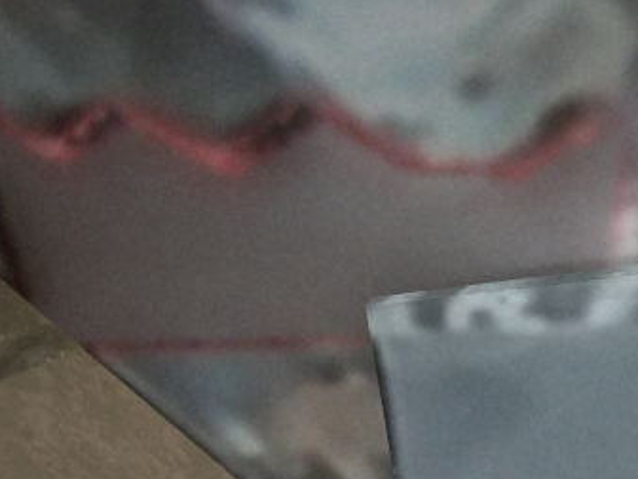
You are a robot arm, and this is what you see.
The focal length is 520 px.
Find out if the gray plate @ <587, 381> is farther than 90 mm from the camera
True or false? false
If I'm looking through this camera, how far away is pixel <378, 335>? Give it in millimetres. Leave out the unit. 70
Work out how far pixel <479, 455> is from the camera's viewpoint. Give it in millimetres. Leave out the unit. 68
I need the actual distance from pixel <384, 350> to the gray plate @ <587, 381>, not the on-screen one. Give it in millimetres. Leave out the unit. 28
